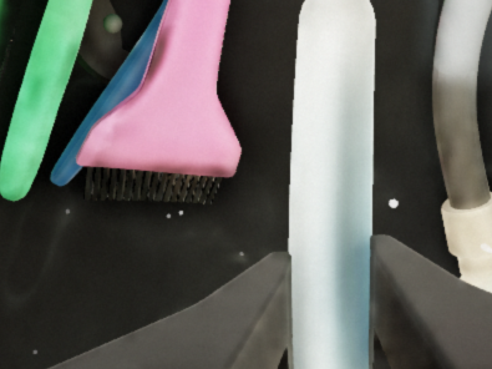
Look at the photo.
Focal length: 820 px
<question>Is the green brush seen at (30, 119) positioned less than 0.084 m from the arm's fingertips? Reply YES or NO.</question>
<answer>NO</answer>
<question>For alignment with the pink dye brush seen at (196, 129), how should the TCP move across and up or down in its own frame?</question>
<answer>left 0.051 m / down 0.053 m</answer>
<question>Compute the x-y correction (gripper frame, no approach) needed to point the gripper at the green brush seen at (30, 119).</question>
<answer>left 0.107 m / down 0.044 m</answer>
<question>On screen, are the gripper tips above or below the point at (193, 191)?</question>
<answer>below</answer>
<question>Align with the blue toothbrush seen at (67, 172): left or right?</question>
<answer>left</answer>
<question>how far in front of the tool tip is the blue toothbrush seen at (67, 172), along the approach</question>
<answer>roughly 0.181 m</answer>
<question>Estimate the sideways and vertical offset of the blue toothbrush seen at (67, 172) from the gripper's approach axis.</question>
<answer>left 0.099 m / down 0.067 m</answer>
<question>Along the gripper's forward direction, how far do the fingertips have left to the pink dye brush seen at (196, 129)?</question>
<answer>roughly 0.189 m</answer>
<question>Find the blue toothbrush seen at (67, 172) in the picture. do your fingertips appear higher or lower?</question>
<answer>lower</answer>
